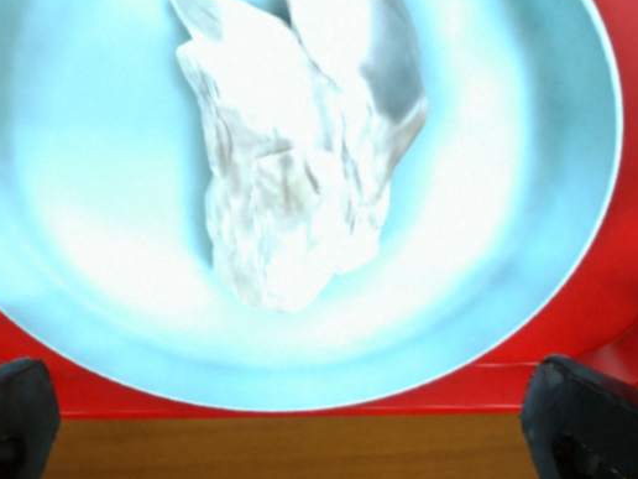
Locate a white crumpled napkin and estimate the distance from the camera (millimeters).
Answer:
(351,89), 123 millimeters

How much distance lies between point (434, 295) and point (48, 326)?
13.7 centimetres

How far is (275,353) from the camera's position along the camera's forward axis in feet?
0.693

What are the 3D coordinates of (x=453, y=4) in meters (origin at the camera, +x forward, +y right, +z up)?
(0.124, 0.032, 0.056)

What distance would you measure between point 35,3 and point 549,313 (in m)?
0.199

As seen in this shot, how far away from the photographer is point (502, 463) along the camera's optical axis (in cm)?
30.1

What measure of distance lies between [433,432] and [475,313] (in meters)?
0.116

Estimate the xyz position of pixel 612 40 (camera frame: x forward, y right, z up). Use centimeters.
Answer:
(13.6, 7.4, 5.1)

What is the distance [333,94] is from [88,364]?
13.1 cm

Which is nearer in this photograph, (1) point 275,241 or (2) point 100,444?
(1) point 275,241

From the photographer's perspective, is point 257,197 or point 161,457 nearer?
point 257,197

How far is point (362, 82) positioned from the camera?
0.401ft

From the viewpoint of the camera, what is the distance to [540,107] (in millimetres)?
142

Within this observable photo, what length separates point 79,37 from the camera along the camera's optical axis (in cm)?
12.4

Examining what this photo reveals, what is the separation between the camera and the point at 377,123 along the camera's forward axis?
0.127 metres

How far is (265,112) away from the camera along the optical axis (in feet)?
0.414

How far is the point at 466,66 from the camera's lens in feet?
0.442

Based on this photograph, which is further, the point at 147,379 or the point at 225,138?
the point at 147,379
